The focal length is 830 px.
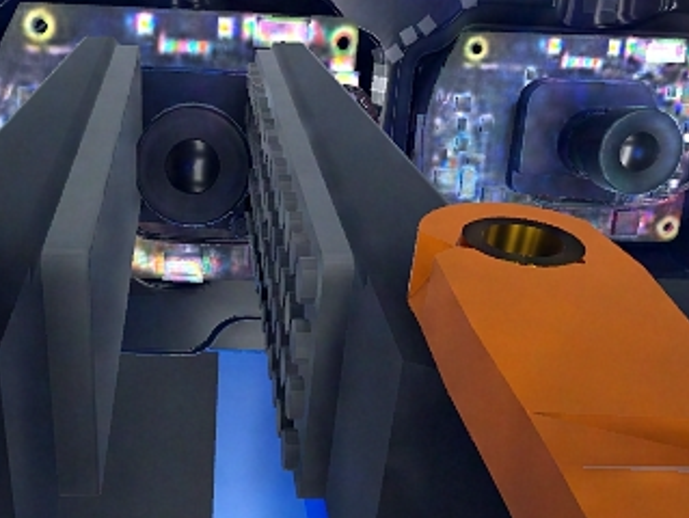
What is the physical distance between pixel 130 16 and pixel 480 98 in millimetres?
76

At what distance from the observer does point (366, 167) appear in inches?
2.62

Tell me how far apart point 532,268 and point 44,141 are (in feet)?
0.139

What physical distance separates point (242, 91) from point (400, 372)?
82 millimetres

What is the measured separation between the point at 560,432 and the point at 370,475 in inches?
0.77

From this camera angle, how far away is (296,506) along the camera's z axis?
105.1 cm

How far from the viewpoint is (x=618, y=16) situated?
169 millimetres

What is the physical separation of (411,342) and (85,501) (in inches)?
22.96

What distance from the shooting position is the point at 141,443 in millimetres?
565

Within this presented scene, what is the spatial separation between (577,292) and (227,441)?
1.009 meters

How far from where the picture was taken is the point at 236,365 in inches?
38.90

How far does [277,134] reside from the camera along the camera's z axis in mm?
80

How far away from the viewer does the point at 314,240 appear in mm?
57

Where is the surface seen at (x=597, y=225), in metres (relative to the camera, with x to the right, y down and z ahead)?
(0.050, -0.006, 0.178)

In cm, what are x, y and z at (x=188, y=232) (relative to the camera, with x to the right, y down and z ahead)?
(-2.4, -0.4, 12.5)

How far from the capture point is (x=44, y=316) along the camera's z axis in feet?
0.167

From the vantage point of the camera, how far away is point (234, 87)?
4.55 inches

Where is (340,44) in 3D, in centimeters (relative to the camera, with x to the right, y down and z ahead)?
(-0.1, -4.0, 16.0)
